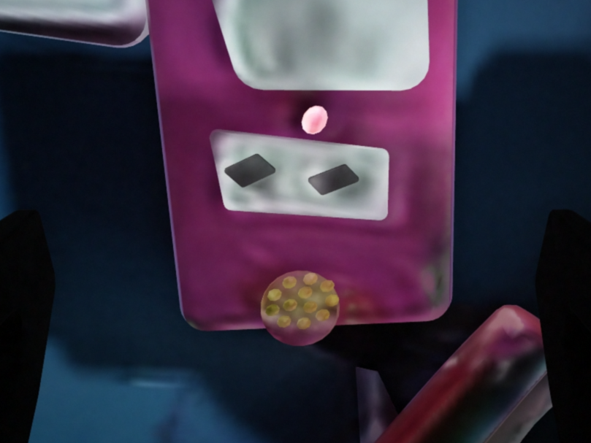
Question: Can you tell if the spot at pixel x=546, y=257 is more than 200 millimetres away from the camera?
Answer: No.

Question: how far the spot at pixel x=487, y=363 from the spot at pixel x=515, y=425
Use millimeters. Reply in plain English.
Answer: Looks like 20 millimetres.

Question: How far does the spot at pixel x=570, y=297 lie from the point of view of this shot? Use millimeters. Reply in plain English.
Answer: 110 millimetres from the camera.

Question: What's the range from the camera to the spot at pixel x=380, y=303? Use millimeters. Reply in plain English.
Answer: Depth: 171 millimetres.

